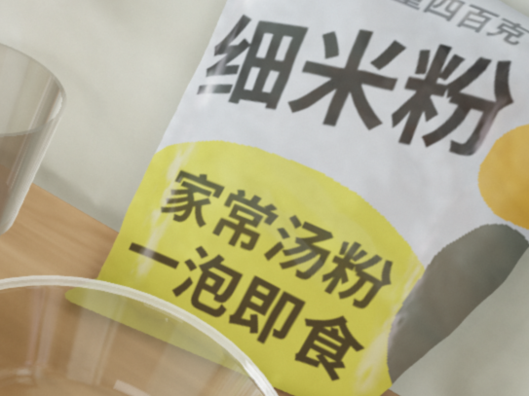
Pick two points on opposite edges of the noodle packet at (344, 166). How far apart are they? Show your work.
Physical size ≈ 13.6 cm
Edge pixels: (192, 77), (514, 266)
Apparent size = sqrt((514 - 192)^2 + (266 - 77)^2) = 373 px
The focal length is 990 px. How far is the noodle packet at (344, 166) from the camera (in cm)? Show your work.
Distance from the camera = focal length * physical size / apparent size = 990 * 13.6 / 373 = 36.1 cm
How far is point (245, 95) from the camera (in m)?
0.36
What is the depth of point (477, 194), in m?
0.34
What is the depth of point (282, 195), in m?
0.36
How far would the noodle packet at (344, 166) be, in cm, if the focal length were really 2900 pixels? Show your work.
Distance from the camera = focal length * physical size / apparent size = 2900 * 13.6 / 373 = 105.7 cm
